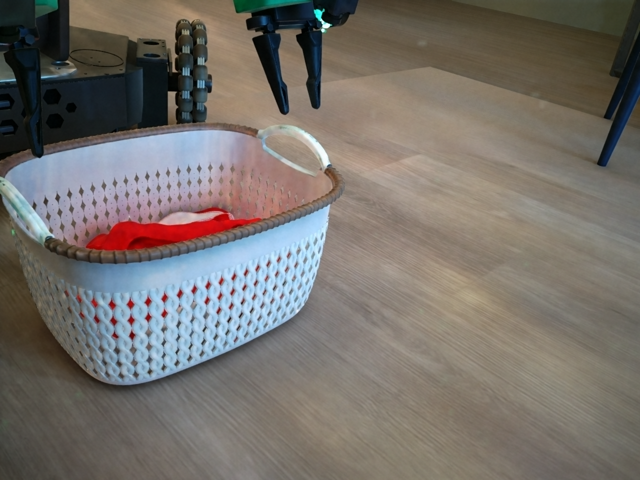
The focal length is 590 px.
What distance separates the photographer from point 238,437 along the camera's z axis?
47.9cm

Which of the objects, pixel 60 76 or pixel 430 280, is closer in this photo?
pixel 430 280

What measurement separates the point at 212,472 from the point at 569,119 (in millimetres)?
1286

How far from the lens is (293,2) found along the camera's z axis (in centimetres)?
54.2

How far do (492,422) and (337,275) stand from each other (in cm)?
25.5

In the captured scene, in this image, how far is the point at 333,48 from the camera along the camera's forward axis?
187.3 cm

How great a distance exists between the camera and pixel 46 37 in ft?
2.766

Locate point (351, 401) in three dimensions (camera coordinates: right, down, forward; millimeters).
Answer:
(28, 144, 529)

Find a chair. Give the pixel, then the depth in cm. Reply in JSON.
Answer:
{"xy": [631, 94], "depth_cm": 109.4}

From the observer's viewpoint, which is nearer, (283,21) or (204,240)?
(204,240)

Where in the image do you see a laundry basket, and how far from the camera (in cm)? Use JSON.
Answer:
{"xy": [186, 259], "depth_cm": 45.6}

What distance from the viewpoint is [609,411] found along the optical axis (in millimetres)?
553

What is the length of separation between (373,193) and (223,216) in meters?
0.311

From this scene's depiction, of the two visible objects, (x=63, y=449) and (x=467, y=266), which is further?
(x=467, y=266)

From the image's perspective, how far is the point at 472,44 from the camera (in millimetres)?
2209

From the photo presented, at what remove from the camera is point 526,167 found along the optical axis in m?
1.106

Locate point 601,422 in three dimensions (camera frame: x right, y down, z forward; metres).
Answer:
(0.256, 0.166, 0.540)

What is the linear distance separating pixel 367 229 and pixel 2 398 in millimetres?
489

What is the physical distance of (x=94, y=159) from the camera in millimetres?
603
